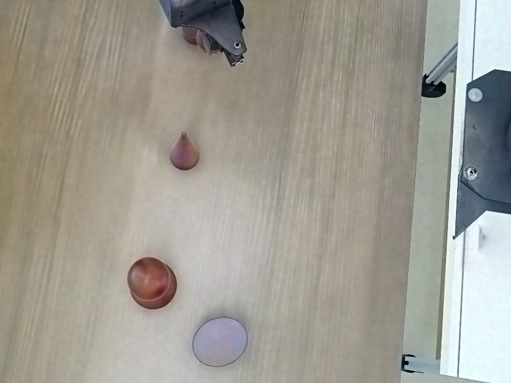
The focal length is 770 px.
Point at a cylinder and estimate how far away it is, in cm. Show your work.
Location: (222, 347)
Edge pixels: (193, 350), (246, 333)
Size in pixels = √((246 - 193)² + (350 - 333)²) = 56 px
Actual size ≈ 4.2 cm
Depth = focal length × actual size / size in pixels = 770 × 4.2 / 56 = 57.8 cm
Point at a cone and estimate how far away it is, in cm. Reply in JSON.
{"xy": [180, 150], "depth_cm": 61.0}
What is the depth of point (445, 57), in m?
1.26
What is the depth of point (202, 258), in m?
0.63
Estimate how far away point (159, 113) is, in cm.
66.6
